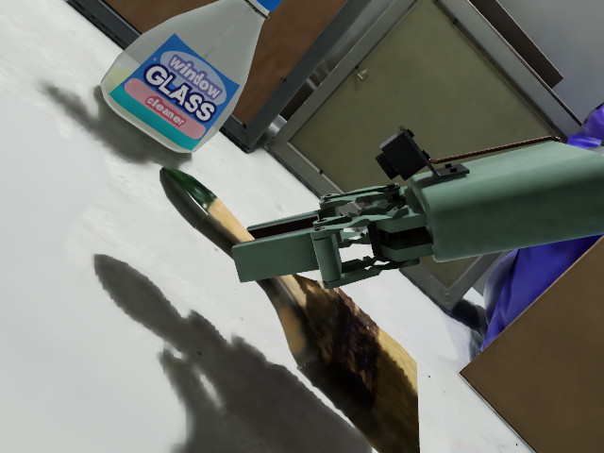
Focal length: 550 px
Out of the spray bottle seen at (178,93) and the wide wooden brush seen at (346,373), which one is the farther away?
the spray bottle
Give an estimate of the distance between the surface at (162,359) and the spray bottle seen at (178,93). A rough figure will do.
about 10in
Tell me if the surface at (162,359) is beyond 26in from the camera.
no
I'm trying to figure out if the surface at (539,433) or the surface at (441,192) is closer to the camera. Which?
the surface at (441,192)
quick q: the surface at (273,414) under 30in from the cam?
yes
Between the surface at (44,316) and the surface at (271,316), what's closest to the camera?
the surface at (44,316)
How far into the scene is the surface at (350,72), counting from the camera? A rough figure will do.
about 28in
